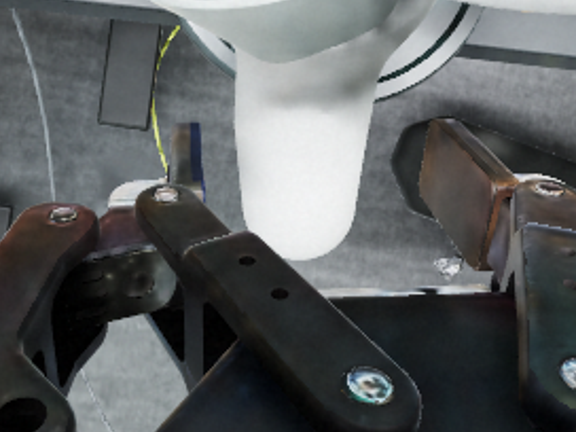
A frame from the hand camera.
### Camera distance of point (229, 100) (inches)? Roughly is fine.
about 37 inches

### How far does point (159, 405) lie from the point of view of this shot (inches)? Roughly is fine.
about 38 inches

### Tell me the distance between the camera and point (255, 380). In inches, please. Roughly is fine.
about 3 inches

### Next: point (34, 325) or point (570, 151), which is closer to the camera?
point (34, 325)

### How far does point (185, 164) lie from the point of view of this shot (inches)? Roughly is fine.
about 5 inches

### Are the camera and point (354, 30) more than 11 inches apart?
no

### dist point (255, 380) to point (229, 100) (inches)? Roughly is fine.
about 35 inches

